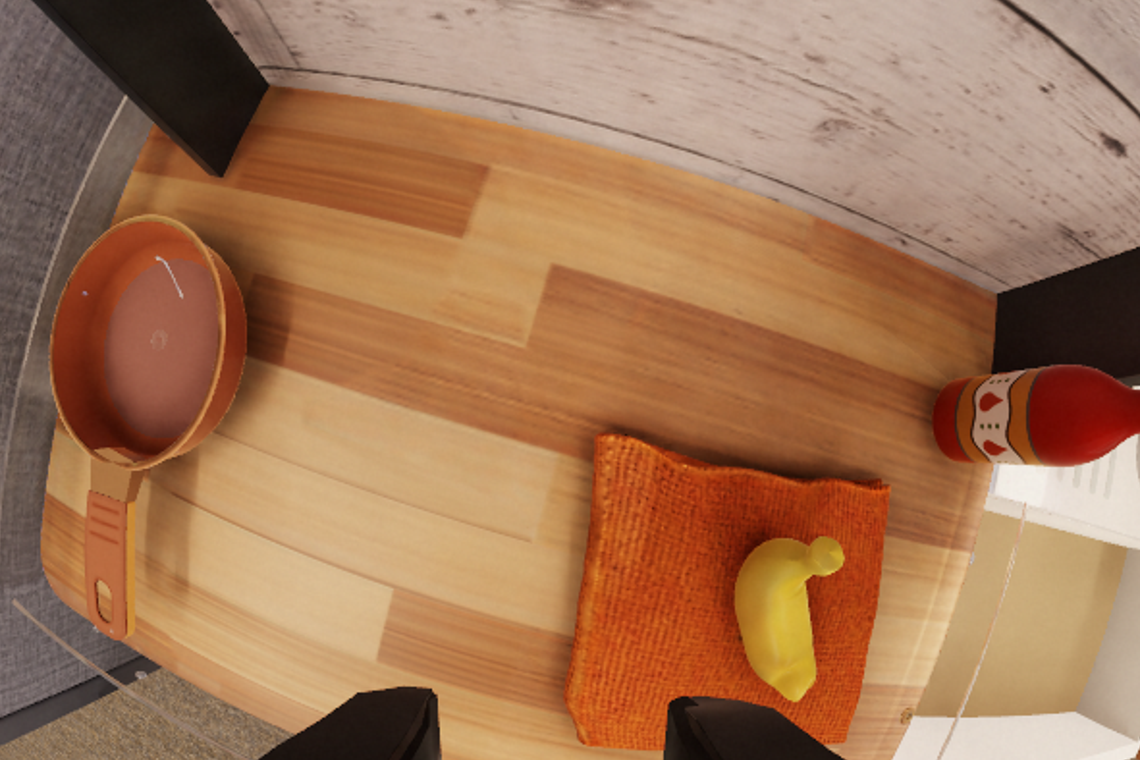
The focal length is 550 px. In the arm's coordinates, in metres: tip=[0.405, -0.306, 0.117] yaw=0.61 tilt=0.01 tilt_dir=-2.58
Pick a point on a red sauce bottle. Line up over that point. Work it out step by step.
Red sauce bottle: at (1077, 425)
Going straight down, the gripper lands at: (545, 592)
Gap right in the picture ≈ 0.149 m
Gap up in the picture ≈ 0.049 m
Picture right, in the arm's axes = (cos(yaw), sin(yaw)) = (cos(0.61), sin(0.61)) = (0.820, 0.573)
Picture up, in the arm's axes = (-sin(yaw), cos(yaw)) = (-0.573, 0.820)
Move = gap right × picture right + gap up × picture up = 0.149 × (0.820, 0.573) + 0.049 × (-0.573, 0.820) = (0.094, 0.126) m
Target = tip + move = (0.405, -0.306) + (0.094, 0.126) = (0.499, -0.180) m
Distance to move = √(0.094² + 0.126²) = 0.157 m
Lined up before moving (within 0.02 m)? 0.157 ≥ 0.02, so no
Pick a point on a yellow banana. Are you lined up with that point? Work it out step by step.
Yellow banana: at (774, 658)
Going straight down, the gripper lands at: (545, 592)
Gap right in the picture ≈ 0.068 m
Gap up in the picture ≈ -0.017 m
Picture right, in the arm's axes = (cos(yaw), sin(yaw)) = (cos(0.61), sin(0.61)) = (0.820, 0.573)
Picture up, in the arm's axes = (-sin(yaw), cos(yaw)) = (-0.573, 0.820)
Move = gap right × picture right + gap up × picture up = 0.068 × (0.820, 0.573) + (-0.017) × (-0.573, 0.820) = (0.066, 0.025) m
Target = tip + move = (0.405, -0.306) + (0.066, 0.025) = (0.471, -0.281) m
Distance to move = √(0.066² + 0.025²) = 0.071 m
Lined up (within 0.02 m)? 0.071 ≥ 0.02, so no
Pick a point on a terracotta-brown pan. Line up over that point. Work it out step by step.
Terracotta-brown pan: at (126, 319)
Going straight down, the gripper lands at: (545, 592)
Gap right in the picture ≈ -0.168 m
Gap up in the picture ≈ 0.094 m
Picture right, in the arm's axes = (cos(yaw), sin(yaw)) = (cos(0.61), sin(0.61)) = (0.820, 0.573)
Picture up, in the arm's axes = (-sin(yaw), cos(yaw)) = (-0.573, 0.820)
Move = gap right × picture right + gap up × picture up = -0.168 × (0.820, 0.573) + 0.094 × (-0.573, 0.820) = (-0.192, -0.019) m
Target = tip + move = (0.405, -0.306) + (-0.192, -0.019) = (0.213, -0.325) m
Distance to move = √((-0.192)² + (-0.019)²) = 0.193 m
Lined up before moving (within 0.02 m)? 0.193 ≥ 0.02, so no
